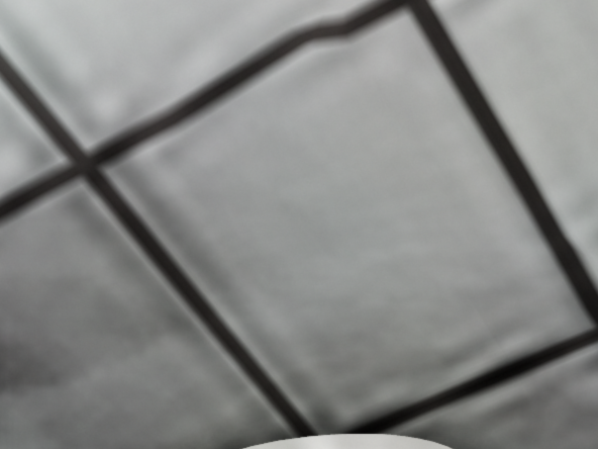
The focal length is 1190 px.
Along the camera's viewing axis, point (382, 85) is 12.0 centimetres out.
